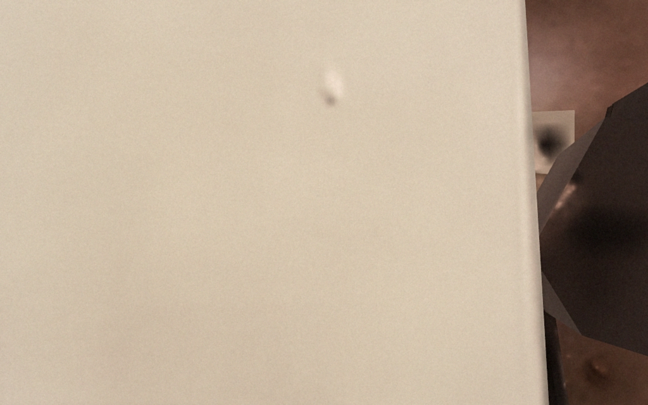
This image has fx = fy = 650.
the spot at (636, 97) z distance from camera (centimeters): 67.1
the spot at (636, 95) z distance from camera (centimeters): 67.2
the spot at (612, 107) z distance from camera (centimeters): 74.4
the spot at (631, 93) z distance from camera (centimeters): 69.0
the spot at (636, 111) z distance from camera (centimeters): 66.2
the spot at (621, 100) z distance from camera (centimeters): 71.8
